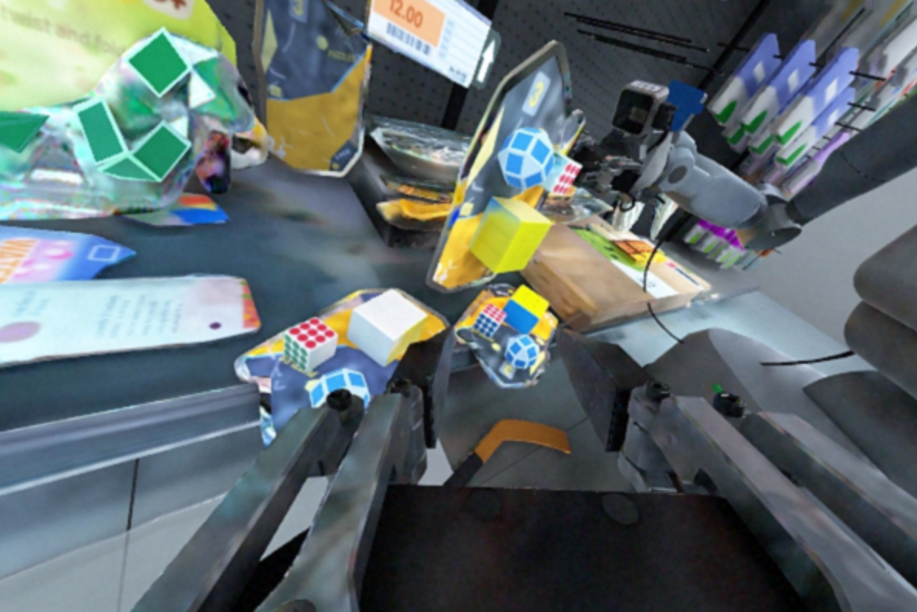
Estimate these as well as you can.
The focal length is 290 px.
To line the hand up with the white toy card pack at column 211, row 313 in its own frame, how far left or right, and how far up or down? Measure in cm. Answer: 24.0 left, 2.7 down
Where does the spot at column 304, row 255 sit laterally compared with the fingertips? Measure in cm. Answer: 24.5 left
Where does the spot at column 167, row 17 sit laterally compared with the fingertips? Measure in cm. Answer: 24.5 left
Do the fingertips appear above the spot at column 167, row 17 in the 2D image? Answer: no
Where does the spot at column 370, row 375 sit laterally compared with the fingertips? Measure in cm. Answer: 12.1 left
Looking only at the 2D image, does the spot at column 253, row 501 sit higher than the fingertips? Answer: no
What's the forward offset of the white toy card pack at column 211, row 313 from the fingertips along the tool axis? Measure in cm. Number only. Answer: 9.8
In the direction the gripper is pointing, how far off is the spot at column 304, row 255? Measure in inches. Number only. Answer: 9.8
